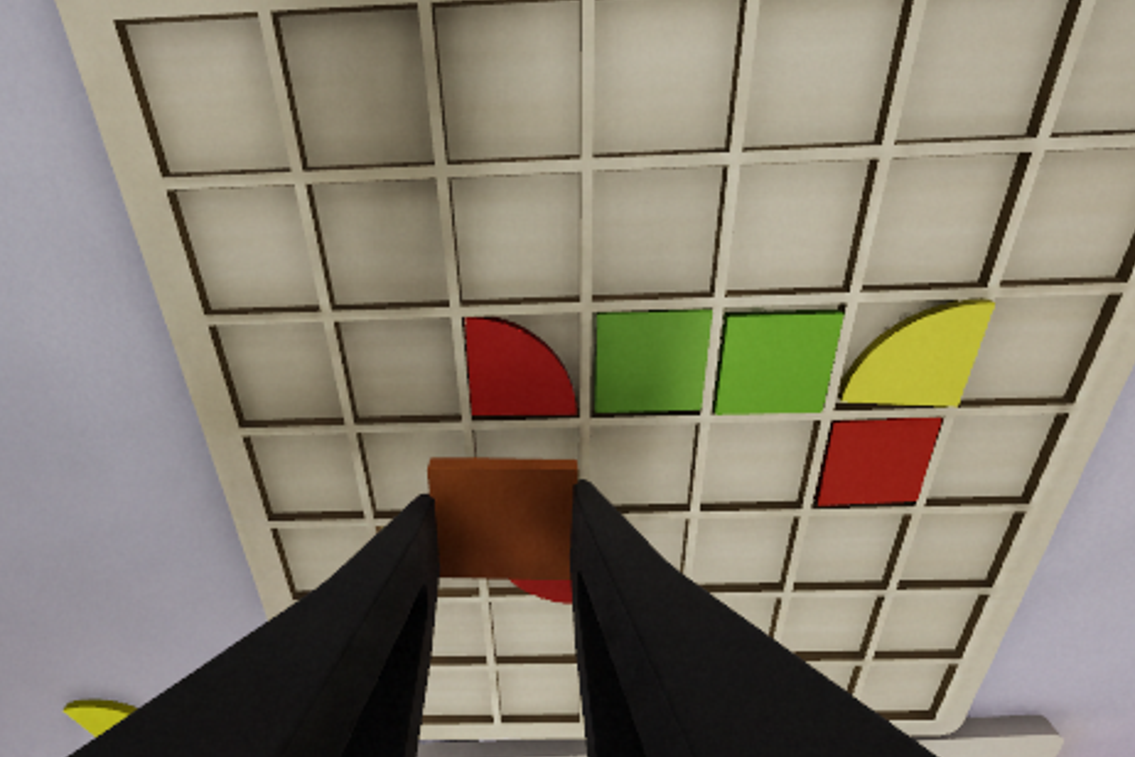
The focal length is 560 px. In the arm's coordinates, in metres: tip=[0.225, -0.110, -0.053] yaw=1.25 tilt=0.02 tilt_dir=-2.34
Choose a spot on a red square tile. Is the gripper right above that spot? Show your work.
Red square tile: pixel (851, 475)
Going straight down, the gripper lands at: (511, 411)
Offset right in the image ≈ 0.083 m
Offset up in the image ≈ -0.017 m
Image right, in the arm's axes = (cos(yaw), sin(yaw)) = (cos(1.25), sin(1.25)) = (0.315, 0.949)
Image up, in the arm's axes = (-sin(yaw), cos(yaw)) = (-0.949, 0.315)
Move = offset right * image right + offset up * image up = 0.083 * (0.315, 0.949) + (-0.017) * (-0.949, 0.315) = (0.042, 0.073) m
New position = tip + move = (0.225, -0.110) + (0.042, 0.073) = (0.267, -0.037) m
Distance to move = sqrt(0.042^2 + 0.073^2) = 0.084 m
Lined up (within 0.02 m)? 0.084 >= 0.02, so no
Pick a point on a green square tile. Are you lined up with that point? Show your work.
Green square tile: pixel (799, 350)
Going straight down, the gripper lands at: (511, 411)
Offset right in the image ≈ 0.063 m
Offset up in the image ≈ 0.017 m
Image right, in the arm's axes = (cos(yaw), sin(yaw)) = (cos(1.25), sin(1.25)) = (0.315, 0.949)
Image up, in the arm's axes = (-sin(yaw), cos(yaw)) = (-0.949, 0.315)
Move = offset right * image right + offset up * image up = 0.063 * (0.315, 0.949) + 0.017 * (-0.949, 0.315) = (0.004, 0.065) m
New position = tip + move = (0.225, -0.110) + (0.004, 0.065) = (0.229, -0.045) m
Distance to move = sqrt(0.004^2 + 0.065^2) = 0.065 m
Lined up (within 0.02 m)? 0.065 >= 0.02, so no
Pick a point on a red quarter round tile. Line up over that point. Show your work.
Red quarter round tile: pixel (499, 355)
Going straight down, the gripper lands at: (511, 411)
Offset right in the image ≈ -0.003 m
Offset up in the image ≈ 0.015 m
Image right, in the arm's axes = (cos(yaw), sin(yaw)) = (cos(1.25), sin(1.25)) = (0.315, 0.949)
Image up, in the arm's axes = (-sin(yaw), cos(yaw)) = (-0.949, 0.315)
Move = offset right * image right + offset up * image up = -0.003 * (0.315, 0.949) + 0.015 * (-0.949, 0.315) = (-0.015, 0.002) m
New position = tip + move = (0.225, -0.110) + (-0.015, 0.002) = (0.210, -0.108) m
Distance to move = sqrt((-0.015)^2 + 0.002^2) = 0.015 m
Already lined up (within 0.02 m)? 0.015 < 0.02, so yes
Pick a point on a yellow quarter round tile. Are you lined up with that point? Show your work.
Yellow quarter round tile: pixel (915, 374)
Going straight down, the gripper lands at: (511, 411)
Offset right in the image ≈ 0.089 m
Offset up in the image ≈ 0.012 m
Image right, in the arm's axes = (cos(yaw), sin(yaw)) = (cos(1.25), sin(1.25)) = (0.315, 0.949)
Image up, in the arm's axes = (-sin(yaw), cos(yaw)) = (-0.949, 0.315)
Move = offset right * image right + offset up * image up = 0.089 * (0.315, 0.949) + 0.012 * (-0.949, 0.315) = (0.017, 0.088) m
New position = tip + move = (0.225, -0.110) + (0.017, 0.088) = (0.242, -0.022) m
Distance to move = sqrt(0.017^2 + 0.088^2) = 0.090 m
Lined up (within 0.02 m)? 0.090 >= 0.02, so no
